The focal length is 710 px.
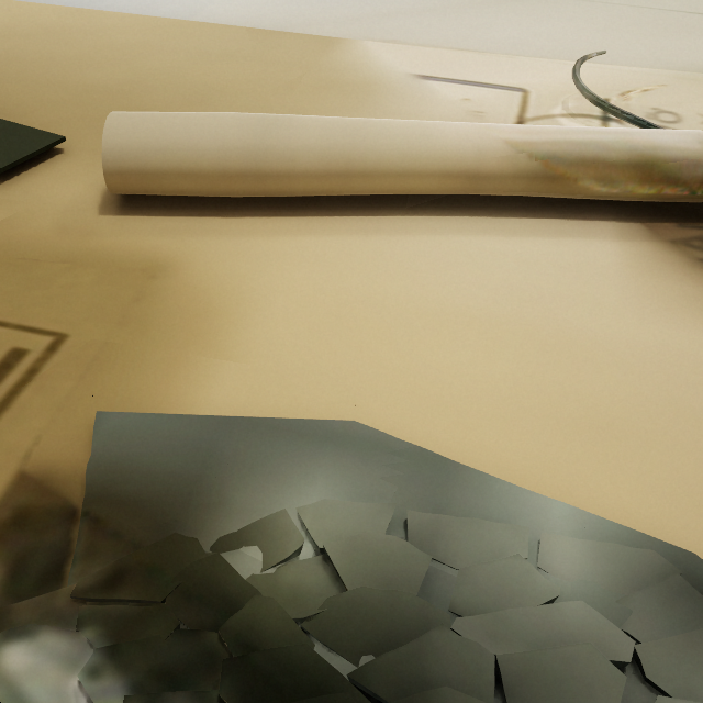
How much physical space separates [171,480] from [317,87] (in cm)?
23.9

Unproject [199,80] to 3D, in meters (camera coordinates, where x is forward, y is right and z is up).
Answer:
(0.331, -0.071, 0.126)

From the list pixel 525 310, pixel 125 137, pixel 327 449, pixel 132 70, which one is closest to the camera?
pixel 327 449

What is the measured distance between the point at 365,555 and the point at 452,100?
0.26 m

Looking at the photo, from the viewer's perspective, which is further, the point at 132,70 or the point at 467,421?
the point at 132,70

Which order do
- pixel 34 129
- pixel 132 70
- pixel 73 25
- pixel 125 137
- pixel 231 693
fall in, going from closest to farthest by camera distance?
pixel 231 693
pixel 125 137
pixel 34 129
pixel 132 70
pixel 73 25

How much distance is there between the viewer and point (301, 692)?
4.19 inches

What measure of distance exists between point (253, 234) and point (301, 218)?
0.063ft

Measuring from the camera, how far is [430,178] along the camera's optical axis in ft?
0.78

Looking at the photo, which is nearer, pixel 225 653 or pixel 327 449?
pixel 225 653

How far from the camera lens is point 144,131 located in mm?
226

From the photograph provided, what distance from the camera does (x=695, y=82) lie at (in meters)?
0.37

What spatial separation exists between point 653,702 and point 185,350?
0.13 metres

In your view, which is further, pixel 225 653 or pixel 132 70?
pixel 132 70

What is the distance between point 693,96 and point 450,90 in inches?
4.80

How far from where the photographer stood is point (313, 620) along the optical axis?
0.12 meters

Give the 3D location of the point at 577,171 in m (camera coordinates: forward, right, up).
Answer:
(0.238, 0.075, 0.060)

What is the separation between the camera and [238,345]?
0.19 meters

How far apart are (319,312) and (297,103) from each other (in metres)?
0.15

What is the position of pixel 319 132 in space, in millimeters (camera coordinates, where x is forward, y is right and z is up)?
(233, -11, 71)

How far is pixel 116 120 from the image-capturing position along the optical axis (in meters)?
0.23

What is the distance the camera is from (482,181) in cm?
23.9

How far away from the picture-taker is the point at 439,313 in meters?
0.20
